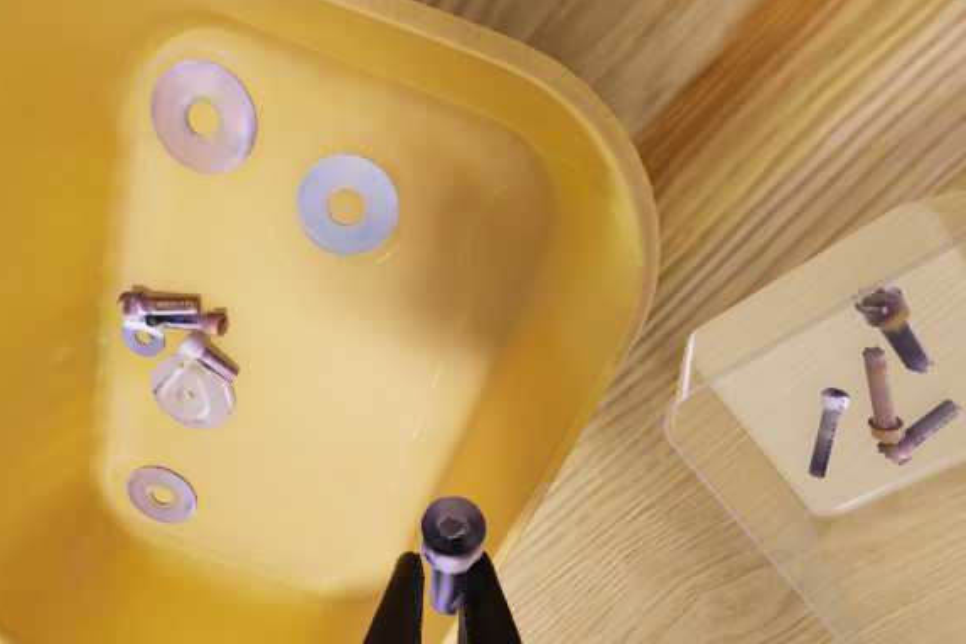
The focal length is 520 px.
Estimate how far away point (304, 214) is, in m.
0.165
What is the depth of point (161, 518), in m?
0.230
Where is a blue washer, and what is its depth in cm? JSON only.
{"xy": [370, 238], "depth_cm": 16.6}
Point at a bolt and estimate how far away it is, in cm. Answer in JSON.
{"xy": [191, 351], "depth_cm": 18.3}
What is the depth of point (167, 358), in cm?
19.4
